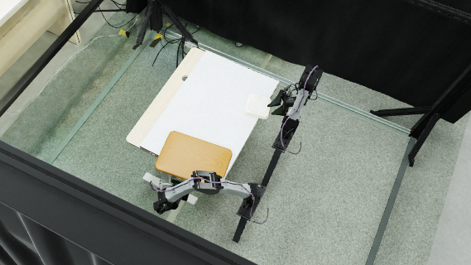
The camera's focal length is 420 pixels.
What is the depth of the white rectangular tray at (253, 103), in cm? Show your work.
Physical size ≈ 14.9 cm
Edges: (245, 103), (270, 109)
Size in pixels = √((270 - 245)² + (109 - 103)²) = 26 px
Depth = focal length · physical size / size in pixels = 420 · 14.9 / 26 = 240.7 cm
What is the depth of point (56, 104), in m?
3.186
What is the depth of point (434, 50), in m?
2.781
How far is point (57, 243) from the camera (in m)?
1.108
